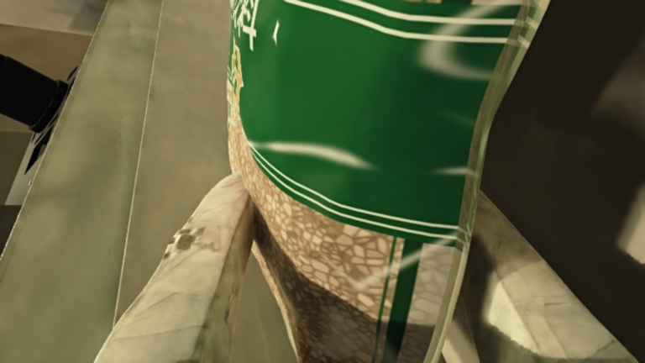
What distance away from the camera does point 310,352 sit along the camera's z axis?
0.100m

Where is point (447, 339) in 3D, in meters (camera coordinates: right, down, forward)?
(0.059, 0.075, 0.179)

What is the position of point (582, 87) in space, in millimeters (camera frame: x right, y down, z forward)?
(83, -30, 120)

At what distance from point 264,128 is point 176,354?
0.047 meters

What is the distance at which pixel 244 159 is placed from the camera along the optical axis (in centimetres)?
10.7

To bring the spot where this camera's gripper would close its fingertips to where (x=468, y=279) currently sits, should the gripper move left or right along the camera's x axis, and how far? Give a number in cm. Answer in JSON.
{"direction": "right", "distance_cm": 3.0}

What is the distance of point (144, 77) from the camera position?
12.38 inches

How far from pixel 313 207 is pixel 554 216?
9.4cm

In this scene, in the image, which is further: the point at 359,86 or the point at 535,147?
the point at 535,147

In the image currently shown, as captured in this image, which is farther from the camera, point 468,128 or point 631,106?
point 631,106

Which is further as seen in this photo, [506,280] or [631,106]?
[631,106]

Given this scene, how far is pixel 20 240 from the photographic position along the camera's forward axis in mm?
186

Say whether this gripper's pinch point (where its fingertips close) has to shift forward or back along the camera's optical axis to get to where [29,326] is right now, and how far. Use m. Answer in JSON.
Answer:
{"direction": "forward", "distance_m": 0.033}

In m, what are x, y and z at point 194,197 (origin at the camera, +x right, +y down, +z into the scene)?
(-0.073, 0.009, 0.213)

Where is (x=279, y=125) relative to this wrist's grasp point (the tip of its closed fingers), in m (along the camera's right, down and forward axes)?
(-0.016, -0.012, -0.049)

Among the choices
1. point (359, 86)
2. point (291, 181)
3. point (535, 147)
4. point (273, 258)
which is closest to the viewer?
point (359, 86)

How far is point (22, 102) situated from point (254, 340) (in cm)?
57.6

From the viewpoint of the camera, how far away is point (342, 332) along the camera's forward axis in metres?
0.092

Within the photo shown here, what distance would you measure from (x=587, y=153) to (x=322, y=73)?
0.325 feet

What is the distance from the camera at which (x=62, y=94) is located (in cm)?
56.7

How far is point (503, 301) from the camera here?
0.077 meters

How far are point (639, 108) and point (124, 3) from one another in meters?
0.459

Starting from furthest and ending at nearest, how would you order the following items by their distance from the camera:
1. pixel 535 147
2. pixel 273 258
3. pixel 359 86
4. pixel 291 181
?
pixel 535 147
pixel 273 258
pixel 291 181
pixel 359 86

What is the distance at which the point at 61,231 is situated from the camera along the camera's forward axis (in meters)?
0.195

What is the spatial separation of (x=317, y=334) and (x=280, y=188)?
4.0 cm

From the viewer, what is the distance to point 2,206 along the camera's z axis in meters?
0.388

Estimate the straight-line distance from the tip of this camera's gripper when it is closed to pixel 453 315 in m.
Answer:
0.095
